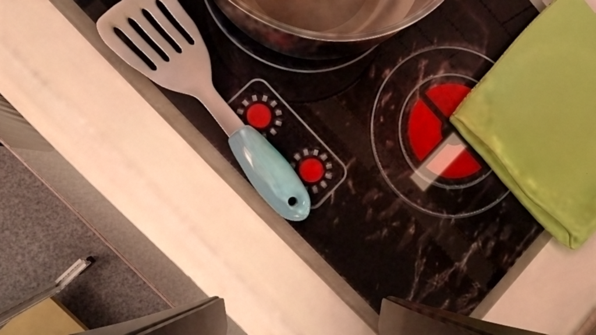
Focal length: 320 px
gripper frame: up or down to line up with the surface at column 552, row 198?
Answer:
down
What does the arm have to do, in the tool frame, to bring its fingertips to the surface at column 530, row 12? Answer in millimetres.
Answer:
128 mm to the right, 70 mm up, 140 mm forward
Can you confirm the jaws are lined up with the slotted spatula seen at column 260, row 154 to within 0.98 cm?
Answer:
no
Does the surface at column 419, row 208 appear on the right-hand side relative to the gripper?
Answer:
yes
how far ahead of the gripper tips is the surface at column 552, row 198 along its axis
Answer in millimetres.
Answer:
approximately 87 mm
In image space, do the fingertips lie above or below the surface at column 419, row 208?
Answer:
below
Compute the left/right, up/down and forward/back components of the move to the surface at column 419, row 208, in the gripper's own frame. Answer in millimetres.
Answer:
62 mm to the right, 21 mm down, 81 mm forward
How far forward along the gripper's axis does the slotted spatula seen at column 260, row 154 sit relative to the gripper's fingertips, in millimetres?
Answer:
approximately 76 mm
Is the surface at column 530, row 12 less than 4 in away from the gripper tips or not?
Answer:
no
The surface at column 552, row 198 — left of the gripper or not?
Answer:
no
